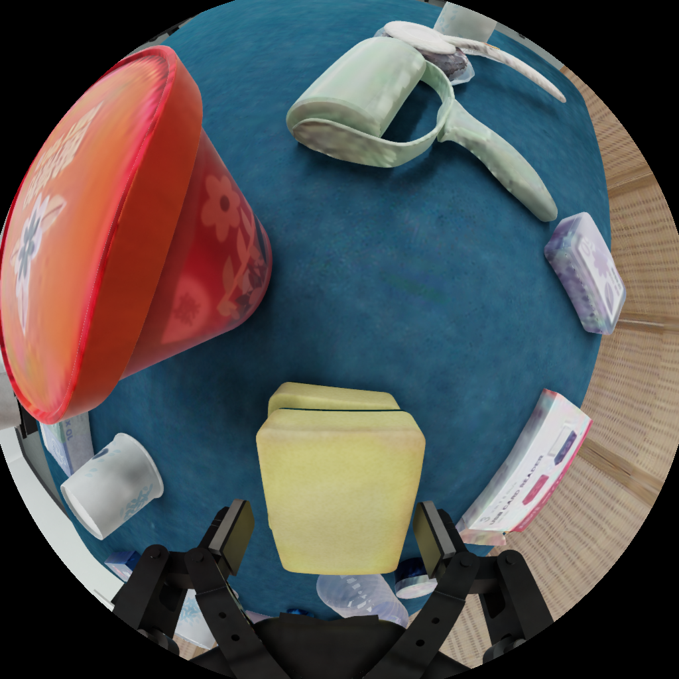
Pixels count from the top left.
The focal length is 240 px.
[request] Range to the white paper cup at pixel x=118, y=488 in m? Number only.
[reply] 0.109
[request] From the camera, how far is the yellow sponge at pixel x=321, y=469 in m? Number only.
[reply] 0.093
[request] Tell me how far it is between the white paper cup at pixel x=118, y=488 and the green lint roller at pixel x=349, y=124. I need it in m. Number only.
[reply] 0.292
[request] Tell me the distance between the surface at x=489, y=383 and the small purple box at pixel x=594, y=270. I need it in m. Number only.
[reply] 0.124
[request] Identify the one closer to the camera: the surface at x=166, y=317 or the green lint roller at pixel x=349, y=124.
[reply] surface at x=166, y=317
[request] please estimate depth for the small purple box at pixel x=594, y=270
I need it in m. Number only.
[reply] 0.104
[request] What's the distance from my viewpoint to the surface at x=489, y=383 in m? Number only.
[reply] 0.144
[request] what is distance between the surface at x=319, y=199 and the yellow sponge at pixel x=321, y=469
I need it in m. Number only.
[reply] 0.147
